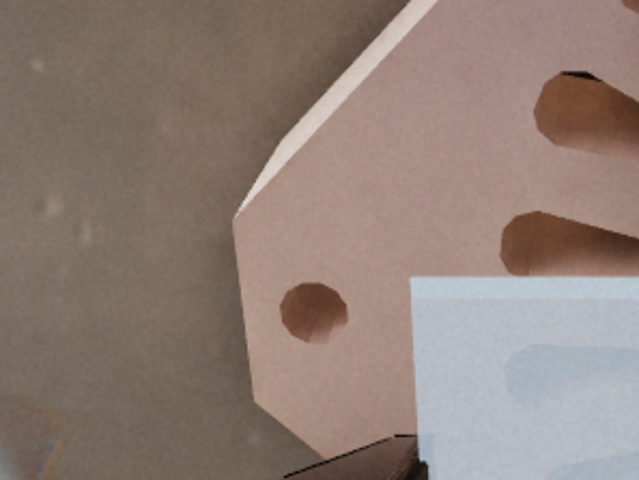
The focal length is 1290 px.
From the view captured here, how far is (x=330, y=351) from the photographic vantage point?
0.126 m

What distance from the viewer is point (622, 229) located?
0.379ft

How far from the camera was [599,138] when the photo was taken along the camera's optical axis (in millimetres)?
117

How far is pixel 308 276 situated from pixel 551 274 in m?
0.023

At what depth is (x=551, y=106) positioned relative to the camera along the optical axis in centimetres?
12.2

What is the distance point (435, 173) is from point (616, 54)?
0.020m

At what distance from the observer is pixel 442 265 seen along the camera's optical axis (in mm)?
120

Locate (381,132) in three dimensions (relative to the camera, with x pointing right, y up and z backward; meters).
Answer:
(0.006, 0.010, -0.116)

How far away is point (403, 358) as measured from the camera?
0.125m

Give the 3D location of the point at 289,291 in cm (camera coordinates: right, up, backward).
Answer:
(-0.3, -0.5, -12.9)

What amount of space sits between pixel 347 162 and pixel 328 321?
20 mm

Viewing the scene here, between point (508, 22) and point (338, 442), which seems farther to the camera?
point (338, 442)

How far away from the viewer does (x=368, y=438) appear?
13.0 cm

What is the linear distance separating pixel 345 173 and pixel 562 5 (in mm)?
25

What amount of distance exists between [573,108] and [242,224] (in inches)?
1.33

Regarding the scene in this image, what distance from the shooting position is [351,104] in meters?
0.115

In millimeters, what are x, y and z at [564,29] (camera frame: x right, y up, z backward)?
(21, 18, -109)

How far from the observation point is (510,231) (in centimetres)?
12.7
